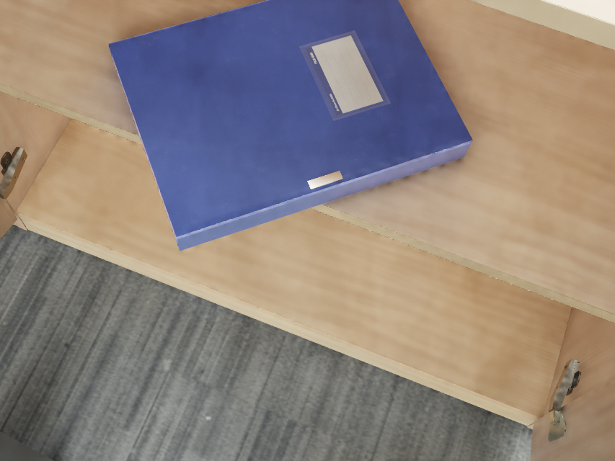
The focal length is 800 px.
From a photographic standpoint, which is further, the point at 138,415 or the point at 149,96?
the point at 138,415

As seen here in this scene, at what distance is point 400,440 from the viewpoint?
1210mm

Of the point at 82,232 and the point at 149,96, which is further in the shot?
the point at 82,232

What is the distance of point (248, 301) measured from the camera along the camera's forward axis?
120.4 centimetres

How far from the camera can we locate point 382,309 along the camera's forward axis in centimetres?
121.2

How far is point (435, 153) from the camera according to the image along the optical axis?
0.81 metres

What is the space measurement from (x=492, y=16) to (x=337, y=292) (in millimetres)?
479

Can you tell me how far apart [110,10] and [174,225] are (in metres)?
0.30

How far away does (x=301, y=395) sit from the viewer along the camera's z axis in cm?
122.8

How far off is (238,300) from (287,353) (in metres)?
0.12

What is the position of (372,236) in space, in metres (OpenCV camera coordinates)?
(0.102, 0.010, 1.258)

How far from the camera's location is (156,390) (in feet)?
4.00

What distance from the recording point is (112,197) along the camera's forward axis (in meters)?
1.26

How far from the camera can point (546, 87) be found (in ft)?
2.93

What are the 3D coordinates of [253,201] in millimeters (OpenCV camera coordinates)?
(-52, -28, 775)

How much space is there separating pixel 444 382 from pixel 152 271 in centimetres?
47.6

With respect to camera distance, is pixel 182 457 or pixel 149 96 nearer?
pixel 149 96

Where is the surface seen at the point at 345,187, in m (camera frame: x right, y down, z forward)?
(0.038, -0.043, 0.802)

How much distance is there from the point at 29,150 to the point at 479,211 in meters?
0.71

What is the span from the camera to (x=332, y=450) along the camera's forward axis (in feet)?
3.93

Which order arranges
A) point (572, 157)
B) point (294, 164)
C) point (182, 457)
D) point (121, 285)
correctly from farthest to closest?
1. point (121, 285)
2. point (182, 457)
3. point (572, 157)
4. point (294, 164)

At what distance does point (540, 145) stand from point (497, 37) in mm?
144

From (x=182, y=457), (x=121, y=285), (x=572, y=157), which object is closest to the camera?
(x=572, y=157)
